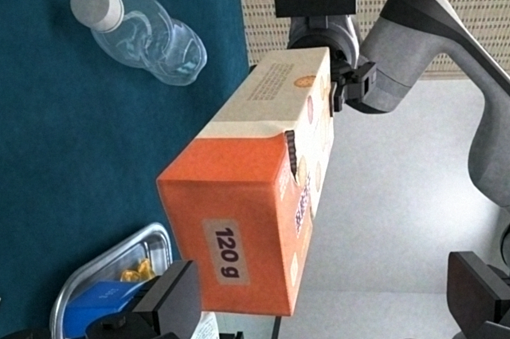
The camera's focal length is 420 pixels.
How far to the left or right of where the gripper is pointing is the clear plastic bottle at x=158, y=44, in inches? left 5.1 inches
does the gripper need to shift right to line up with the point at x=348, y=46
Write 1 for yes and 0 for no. 1
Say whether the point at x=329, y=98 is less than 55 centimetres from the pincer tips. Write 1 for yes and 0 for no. 1
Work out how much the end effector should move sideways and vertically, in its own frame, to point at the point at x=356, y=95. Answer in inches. right 1.5 inches; up 2.4 inches
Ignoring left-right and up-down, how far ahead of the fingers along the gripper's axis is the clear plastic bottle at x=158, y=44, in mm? ~227 millimetres
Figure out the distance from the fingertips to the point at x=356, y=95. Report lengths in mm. ~282 millimetres
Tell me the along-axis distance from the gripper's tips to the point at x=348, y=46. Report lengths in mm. ~387 millimetres
